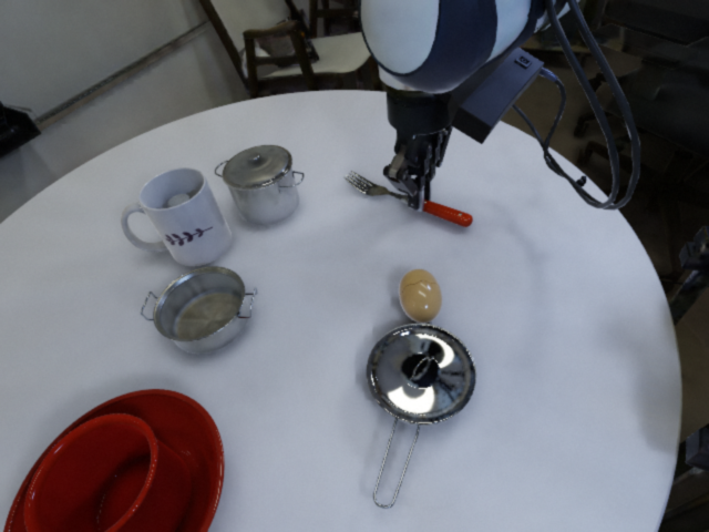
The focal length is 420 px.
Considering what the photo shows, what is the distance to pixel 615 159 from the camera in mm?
318

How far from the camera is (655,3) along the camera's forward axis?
1.51 meters

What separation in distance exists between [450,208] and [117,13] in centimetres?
144.6

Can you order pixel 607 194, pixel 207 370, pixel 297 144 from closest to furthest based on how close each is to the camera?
1. pixel 207 370
2. pixel 297 144
3. pixel 607 194

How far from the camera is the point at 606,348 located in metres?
0.41

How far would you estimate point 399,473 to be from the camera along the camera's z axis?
35.5cm

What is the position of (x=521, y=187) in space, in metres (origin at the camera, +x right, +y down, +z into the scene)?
(0.230, -0.108, 0.577)

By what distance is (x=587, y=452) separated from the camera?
0.35 meters

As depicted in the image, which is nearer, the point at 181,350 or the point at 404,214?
the point at 181,350

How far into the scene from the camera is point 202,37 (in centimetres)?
170.8

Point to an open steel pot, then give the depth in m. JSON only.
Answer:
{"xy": [201, 309], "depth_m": 0.494}

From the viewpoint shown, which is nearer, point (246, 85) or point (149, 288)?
point (149, 288)

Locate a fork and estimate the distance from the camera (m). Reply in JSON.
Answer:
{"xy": [429, 206], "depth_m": 0.549}

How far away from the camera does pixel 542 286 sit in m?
0.47

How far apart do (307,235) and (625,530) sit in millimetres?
434

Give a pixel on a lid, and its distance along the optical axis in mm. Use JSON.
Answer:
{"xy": [402, 374], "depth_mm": 385}

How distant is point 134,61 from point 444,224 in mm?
1449

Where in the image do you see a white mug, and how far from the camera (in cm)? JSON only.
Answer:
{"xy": [193, 224], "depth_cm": 49.7}

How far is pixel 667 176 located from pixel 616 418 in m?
1.35

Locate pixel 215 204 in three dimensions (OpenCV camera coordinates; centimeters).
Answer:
(-17.3, -7.7, 52.2)

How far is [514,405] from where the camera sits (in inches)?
15.07
